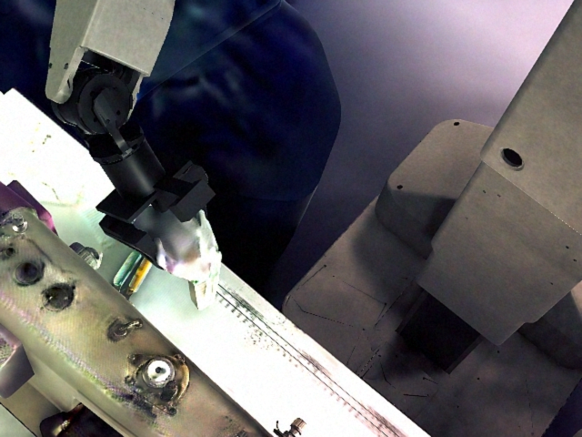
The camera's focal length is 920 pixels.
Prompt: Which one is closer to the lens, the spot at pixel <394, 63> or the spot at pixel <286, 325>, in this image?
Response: spot at pixel <286, 325>

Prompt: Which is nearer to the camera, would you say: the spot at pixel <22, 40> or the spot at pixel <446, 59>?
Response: spot at pixel <22, 40>

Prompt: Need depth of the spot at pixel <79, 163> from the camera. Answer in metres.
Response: 1.22

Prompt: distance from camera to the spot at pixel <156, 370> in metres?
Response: 0.87

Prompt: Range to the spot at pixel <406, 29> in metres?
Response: 2.26

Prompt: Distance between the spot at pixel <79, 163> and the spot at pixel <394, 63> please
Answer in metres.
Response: 1.16

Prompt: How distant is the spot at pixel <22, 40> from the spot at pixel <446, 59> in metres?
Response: 1.12

